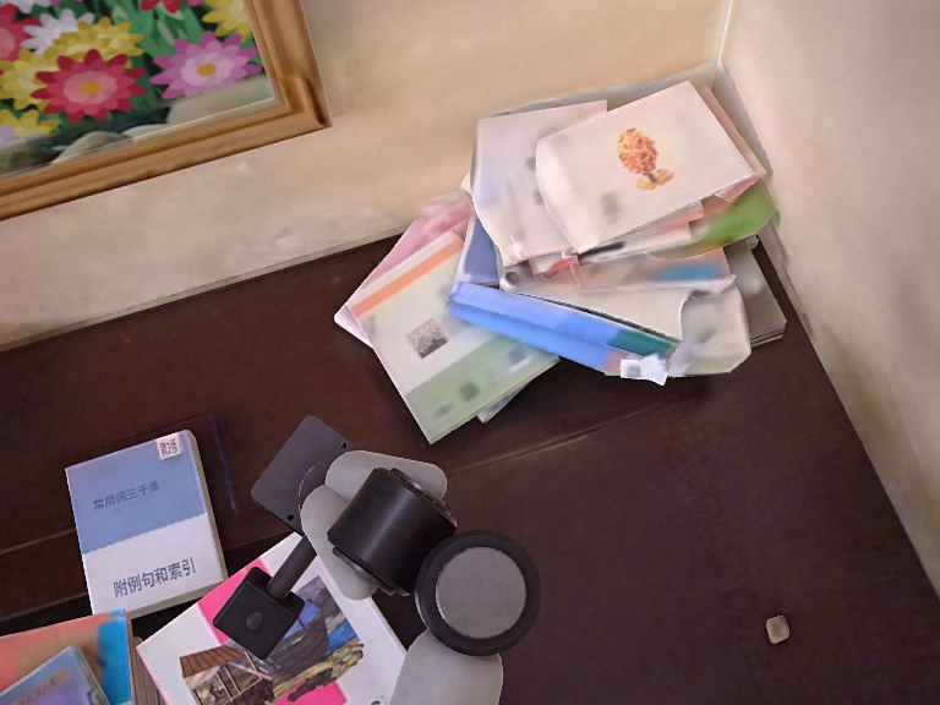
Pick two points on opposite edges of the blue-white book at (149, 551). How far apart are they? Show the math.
Physical size ~ 18.8 cm
Edges: (126, 448), (163, 609)
Size in pixels = sqrt((163 - 126)**2 + (609 - 448)**2) = 165 px
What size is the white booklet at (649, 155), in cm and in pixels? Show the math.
Physical size ~ 22.0 cm
Edges: (544, 203), (720, 124)
Size in pixels = sqrt((720 - 544)**2 + (203 - 124)**2) = 193 px
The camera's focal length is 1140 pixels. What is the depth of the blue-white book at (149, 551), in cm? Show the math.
Distance from the camera = focal length * physical size / size in pixels = 1140 * 18.8 / 165 = 129.9 cm
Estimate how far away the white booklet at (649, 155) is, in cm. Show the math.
Distance from the camera = focal length * physical size / size in pixels = 1140 * 22.0 / 193 = 129.9 cm
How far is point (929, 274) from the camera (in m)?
1.006
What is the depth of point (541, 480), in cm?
127.3
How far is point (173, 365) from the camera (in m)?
1.361
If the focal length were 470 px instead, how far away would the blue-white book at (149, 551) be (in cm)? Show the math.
Distance from the camera = focal length * physical size / size in pixels = 470 * 18.8 / 165 = 53.6 cm
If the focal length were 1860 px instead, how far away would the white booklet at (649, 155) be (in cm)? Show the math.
Distance from the camera = focal length * physical size / size in pixels = 1860 * 22.0 / 193 = 212.0 cm
